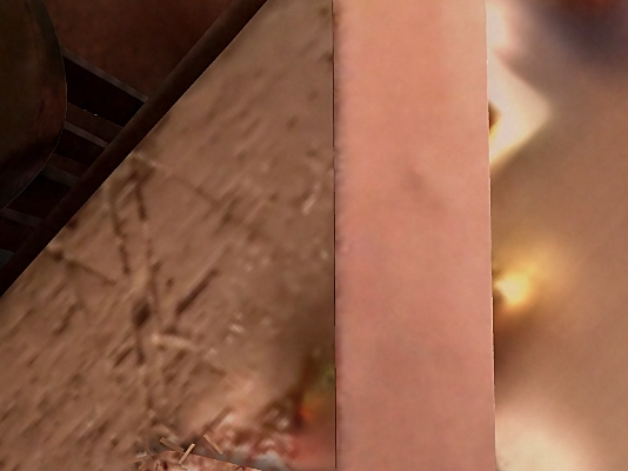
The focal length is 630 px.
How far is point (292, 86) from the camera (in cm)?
24.3
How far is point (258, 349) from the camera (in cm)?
24.0
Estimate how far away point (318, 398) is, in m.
0.240
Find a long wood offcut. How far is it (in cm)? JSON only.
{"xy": [411, 450], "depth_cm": 15.1}
